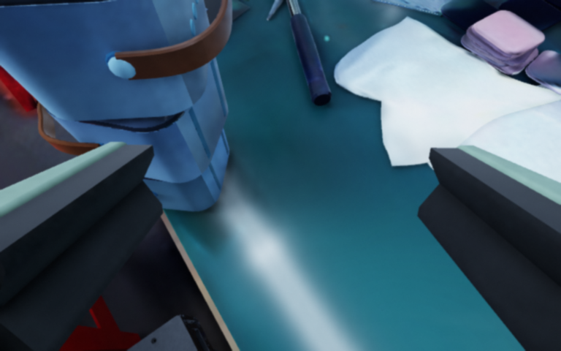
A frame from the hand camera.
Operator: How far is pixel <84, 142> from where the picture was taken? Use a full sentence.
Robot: The distance from the camera to pixel <84, 142> comes out to 18.6 centimeters.
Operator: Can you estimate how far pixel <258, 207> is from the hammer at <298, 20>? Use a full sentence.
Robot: The direct distance between the hammer at <298, 20> and pixel <258, 207> works out to 23.9 centimeters.
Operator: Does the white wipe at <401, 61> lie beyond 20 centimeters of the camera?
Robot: yes
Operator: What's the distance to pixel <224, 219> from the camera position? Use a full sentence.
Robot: Looking through the camera, pixel <224, 219> is about 28.4 centimeters away.
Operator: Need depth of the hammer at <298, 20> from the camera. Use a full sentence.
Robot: The hammer at <298, 20> sits 37.5 centimeters from the camera.
